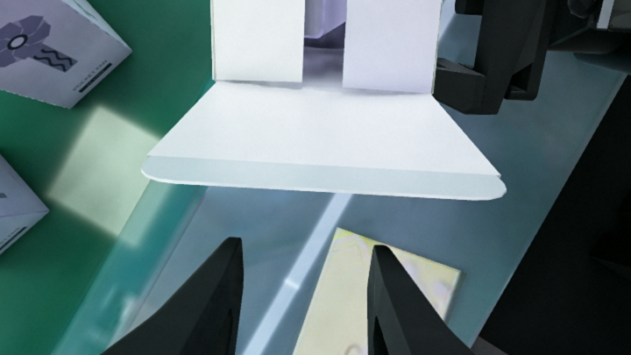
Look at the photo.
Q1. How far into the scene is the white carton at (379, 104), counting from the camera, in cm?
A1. It's about 14.7 cm away.

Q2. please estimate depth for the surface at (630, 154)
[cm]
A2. Maybe 91.1 cm.

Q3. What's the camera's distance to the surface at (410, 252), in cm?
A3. It's about 41.0 cm away.

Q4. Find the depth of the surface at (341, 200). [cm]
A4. Somewhere near 41.0 cm.

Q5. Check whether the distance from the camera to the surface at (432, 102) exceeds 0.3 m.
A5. No

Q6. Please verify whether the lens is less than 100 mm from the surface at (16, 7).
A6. No

